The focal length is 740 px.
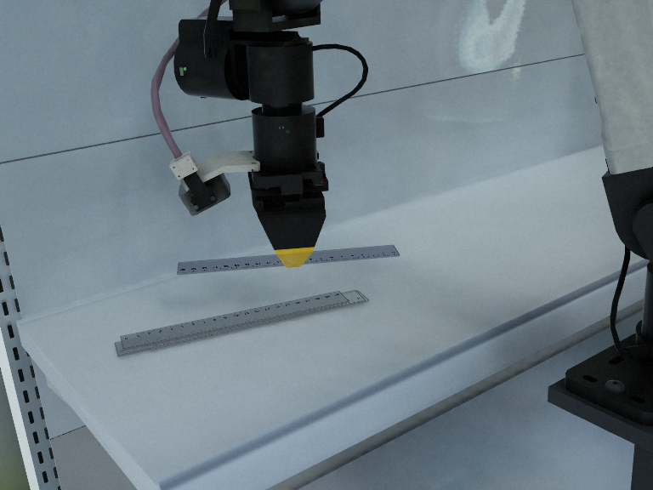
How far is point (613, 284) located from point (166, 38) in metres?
0.51

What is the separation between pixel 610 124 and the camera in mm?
493

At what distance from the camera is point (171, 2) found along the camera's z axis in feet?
2.49

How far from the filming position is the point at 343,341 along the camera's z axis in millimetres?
645

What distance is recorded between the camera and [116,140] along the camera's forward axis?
2.495 feet

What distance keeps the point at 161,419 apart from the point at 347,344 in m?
0.17

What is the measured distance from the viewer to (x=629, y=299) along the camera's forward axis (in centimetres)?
73.3

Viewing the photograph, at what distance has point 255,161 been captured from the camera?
0.66 meters

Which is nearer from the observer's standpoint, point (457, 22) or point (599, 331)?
point (457, 22)

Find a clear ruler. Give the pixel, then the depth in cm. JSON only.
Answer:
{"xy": [288, 310], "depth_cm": 69.5}

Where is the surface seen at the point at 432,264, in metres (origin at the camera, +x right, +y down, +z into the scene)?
(0.114, 0.021, 0.800)

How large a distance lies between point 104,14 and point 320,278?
339mm

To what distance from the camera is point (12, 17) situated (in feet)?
2.22

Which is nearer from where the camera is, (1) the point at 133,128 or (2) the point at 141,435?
(2) the point at 141,435

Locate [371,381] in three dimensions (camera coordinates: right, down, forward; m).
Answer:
(0.035, 0.106, 0.579)

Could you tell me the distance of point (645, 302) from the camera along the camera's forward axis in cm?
53.3

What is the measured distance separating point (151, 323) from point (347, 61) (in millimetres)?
407

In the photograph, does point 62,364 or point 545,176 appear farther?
point 545,176
